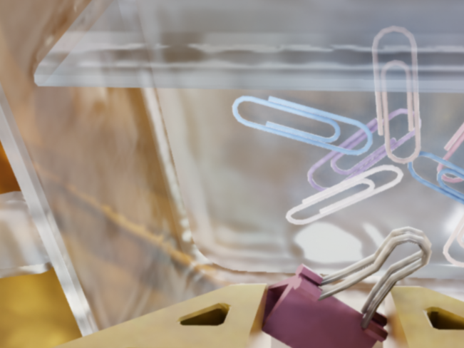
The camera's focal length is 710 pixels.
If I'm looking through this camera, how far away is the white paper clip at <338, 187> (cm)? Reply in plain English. Somewhere near 14.6 centimeters.
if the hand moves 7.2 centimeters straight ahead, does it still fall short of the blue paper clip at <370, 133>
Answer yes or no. no
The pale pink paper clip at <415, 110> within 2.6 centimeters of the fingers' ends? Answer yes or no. no
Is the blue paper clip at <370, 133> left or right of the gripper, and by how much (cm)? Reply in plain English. Looks like 0.9 centimeters to the right.
